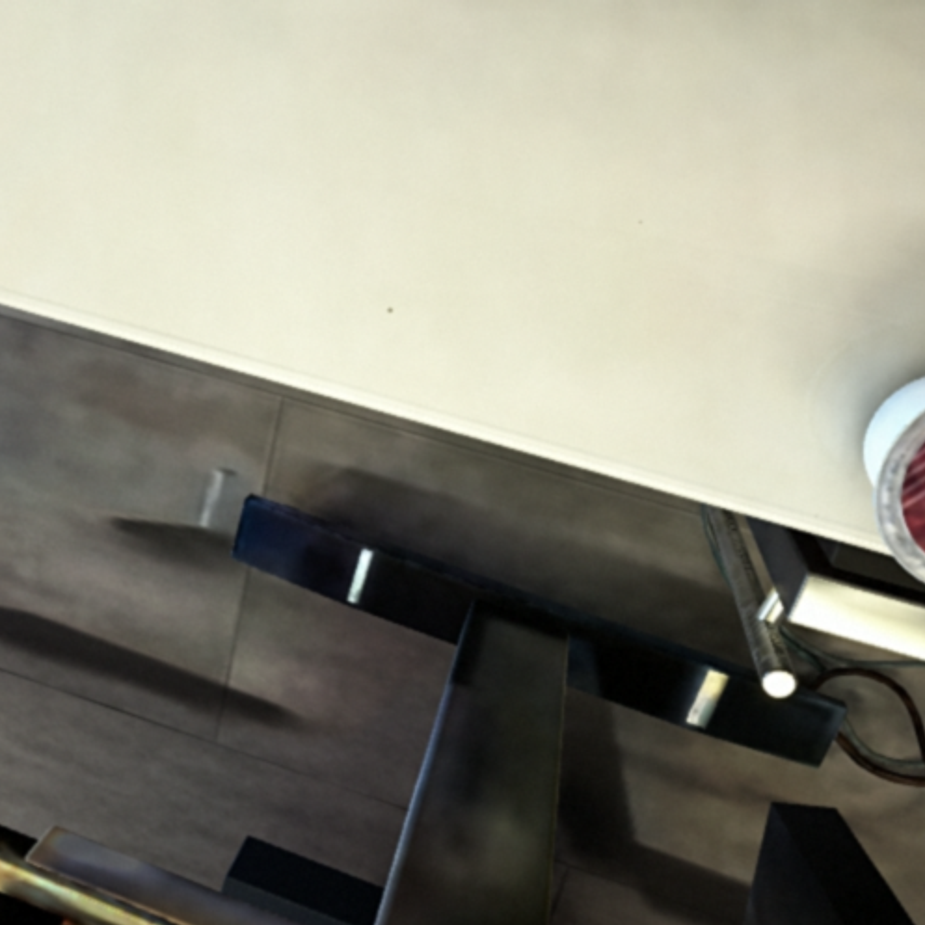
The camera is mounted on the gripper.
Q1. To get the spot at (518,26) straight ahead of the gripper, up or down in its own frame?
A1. To aim directly at the spot at (518,26), the end effector must shift, in its own frame, up.

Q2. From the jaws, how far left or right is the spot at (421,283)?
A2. 27mm to the right, approximately.

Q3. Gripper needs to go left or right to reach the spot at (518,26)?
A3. I'd say right.

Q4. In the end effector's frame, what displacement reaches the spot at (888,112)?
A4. It needs 134mm to the right, 66mm up and 176mm forward.

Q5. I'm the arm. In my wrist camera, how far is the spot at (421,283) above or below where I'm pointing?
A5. Move 21mm up.

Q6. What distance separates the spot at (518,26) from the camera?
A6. It's 274mm away.

